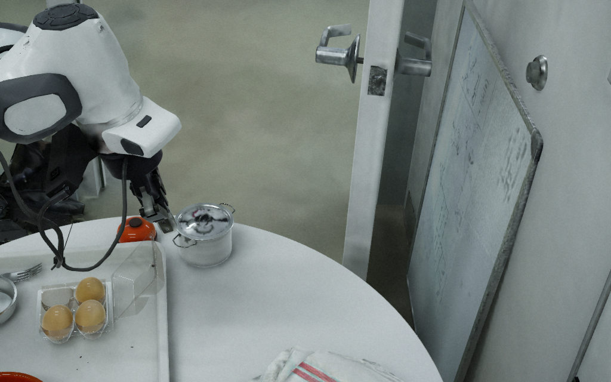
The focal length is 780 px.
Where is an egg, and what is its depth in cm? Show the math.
Position in the image: (59, 314)
Edge pixels: (42, 319), (72, 314)
Size in the image = √((72 - 42)² + (319 - 314)²) = 30 px
True size ≈ 4.2 cm
Distance = focal length · true size / size in the image = 780 · 4.2 / 30 = 109.2 cm
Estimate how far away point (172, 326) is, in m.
1.205
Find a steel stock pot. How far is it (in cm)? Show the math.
Position in the image: (203, 258)
Edge pixels: (179, 250), (231, 247)
Size in the image = √((231 - 179)² + (250 - 247)²) = 52 px
True size ≈ 8.8 cm
Distance = focal length · true size / size in the image = 780 · 8.8 / 52 = 132.0 cm
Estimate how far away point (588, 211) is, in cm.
115.5
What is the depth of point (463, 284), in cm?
173.5
